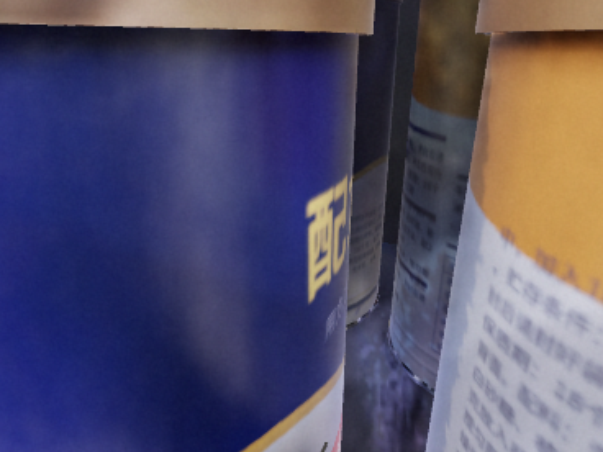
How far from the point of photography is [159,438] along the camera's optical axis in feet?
0.217

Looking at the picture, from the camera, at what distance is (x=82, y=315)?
5.4 centimetres

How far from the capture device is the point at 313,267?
0.259 ft

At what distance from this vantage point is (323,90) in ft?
0.227

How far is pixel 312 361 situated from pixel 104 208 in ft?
0.173

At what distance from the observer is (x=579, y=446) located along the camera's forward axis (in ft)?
0.218

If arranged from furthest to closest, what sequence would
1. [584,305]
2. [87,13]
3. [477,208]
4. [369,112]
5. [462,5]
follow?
[369,112]
[462,5]
[477,208]
[584,305]
[87,13]

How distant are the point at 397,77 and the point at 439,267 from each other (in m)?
0.196

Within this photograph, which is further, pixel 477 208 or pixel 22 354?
pixel 477 208

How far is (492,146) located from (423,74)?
0.410 ft

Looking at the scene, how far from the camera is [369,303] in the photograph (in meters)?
0.290

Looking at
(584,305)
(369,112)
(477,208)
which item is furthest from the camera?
(369,112)

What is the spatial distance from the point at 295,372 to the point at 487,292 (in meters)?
0.041

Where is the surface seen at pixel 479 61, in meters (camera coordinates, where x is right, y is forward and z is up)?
(0.068, 0.163, 0.063)

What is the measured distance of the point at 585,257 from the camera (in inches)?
2.38

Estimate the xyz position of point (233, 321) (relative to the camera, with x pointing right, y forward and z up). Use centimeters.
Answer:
(-1.0, 6.7, -1.5)

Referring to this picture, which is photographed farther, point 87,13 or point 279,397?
point 279,397

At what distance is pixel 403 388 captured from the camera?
230 millimetres

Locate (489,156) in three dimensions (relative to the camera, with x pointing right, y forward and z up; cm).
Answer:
(3.6, 8.3, 1.4)

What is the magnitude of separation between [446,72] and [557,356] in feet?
0.456

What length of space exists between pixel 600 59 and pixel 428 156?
0.142 m

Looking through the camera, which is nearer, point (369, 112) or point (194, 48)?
point (194, 48)

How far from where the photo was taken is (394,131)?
0.358 m
